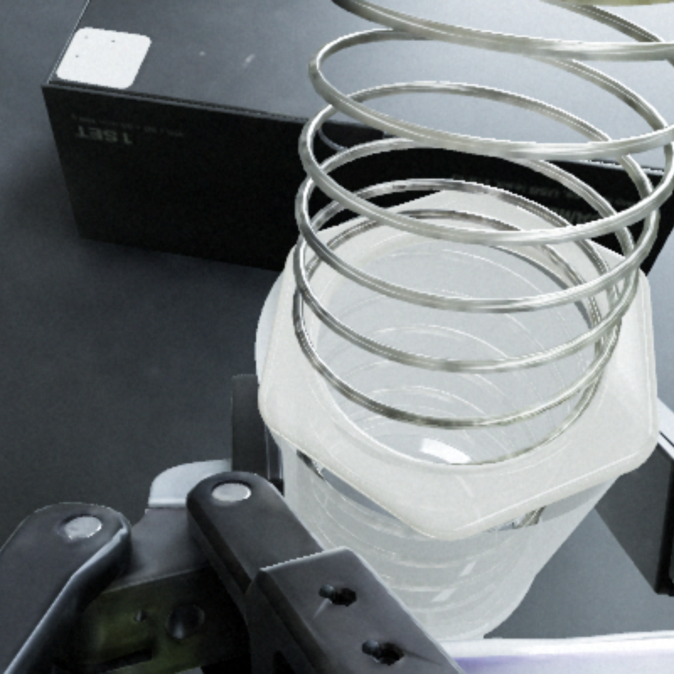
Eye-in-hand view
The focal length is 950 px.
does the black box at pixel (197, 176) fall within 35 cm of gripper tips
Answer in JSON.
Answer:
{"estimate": true}
